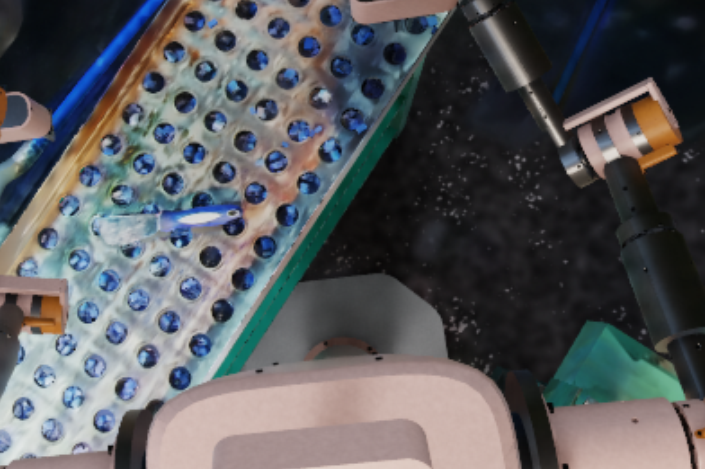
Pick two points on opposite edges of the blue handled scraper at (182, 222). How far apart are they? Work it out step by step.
True size ≈ 21.9 cm
Edge pixels: (99, 232), (242, 216)
Apparent size = √((242 - 99)² + (232 - 216)²) = 144 px
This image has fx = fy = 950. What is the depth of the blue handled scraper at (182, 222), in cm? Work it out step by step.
Distance from the camera = focal length × true size / apparent size = 950 × 21.9 / 144 = 144.5 cm
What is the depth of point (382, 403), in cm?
80.4
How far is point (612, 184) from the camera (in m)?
1.064
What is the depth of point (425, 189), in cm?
220.4
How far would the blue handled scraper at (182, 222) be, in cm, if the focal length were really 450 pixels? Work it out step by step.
Distance from the camera = focal length × true size / apparent size = 450 × 21.9 / 144 = 68.4 cm
